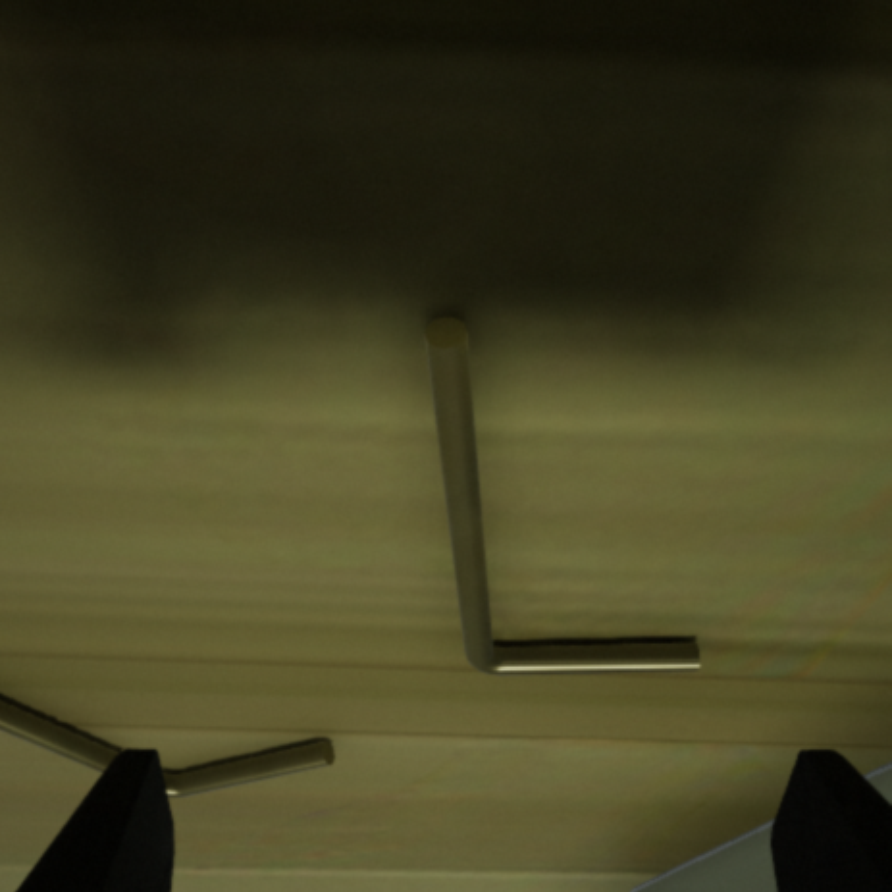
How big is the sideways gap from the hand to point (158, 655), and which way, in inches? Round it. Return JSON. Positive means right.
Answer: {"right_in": -2}
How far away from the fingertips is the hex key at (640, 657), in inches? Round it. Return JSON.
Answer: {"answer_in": 3}
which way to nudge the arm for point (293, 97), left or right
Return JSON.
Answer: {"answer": "left"}
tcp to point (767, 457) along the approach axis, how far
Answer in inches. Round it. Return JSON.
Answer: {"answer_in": 2}
